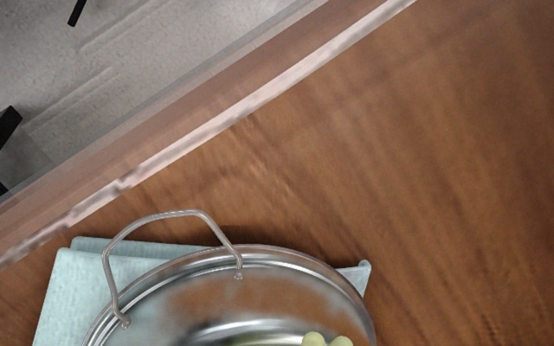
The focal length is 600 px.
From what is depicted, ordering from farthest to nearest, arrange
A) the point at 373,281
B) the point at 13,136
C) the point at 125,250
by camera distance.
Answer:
the point at 13,136
the point at 373,281
the point at 125,250

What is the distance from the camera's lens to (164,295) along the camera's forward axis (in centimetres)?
16.8

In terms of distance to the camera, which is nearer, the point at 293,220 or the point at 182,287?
the point at 182,287

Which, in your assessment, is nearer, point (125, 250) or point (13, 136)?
point (125, 250)

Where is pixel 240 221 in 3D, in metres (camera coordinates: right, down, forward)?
(-0.011, 0.015, 0.187)

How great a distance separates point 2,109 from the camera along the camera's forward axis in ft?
2.766

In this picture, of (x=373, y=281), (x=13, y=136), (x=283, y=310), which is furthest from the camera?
(x=13, y=136)

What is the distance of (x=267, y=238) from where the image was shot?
0.191 m

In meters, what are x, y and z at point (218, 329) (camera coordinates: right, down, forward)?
(-0.015, 0.040, 0.153)

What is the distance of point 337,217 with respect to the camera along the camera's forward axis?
191 mm

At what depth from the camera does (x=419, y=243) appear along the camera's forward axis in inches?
7.85

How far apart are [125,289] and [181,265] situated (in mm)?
18

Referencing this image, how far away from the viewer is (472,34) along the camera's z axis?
0.170 metres

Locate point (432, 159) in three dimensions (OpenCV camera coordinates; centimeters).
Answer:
(4.8, -0.4, 18.6)

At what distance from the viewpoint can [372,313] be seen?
0.210 metres

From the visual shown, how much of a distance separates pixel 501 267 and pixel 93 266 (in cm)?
13.7

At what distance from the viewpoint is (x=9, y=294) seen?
18.7 cm

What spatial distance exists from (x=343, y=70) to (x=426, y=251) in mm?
71

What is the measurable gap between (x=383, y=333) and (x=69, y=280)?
0.360ft

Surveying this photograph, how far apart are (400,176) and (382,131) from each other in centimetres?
1.7

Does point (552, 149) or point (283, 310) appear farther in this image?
point (552, 149)

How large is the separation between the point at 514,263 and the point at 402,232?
1.78 inches

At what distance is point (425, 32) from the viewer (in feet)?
0.551
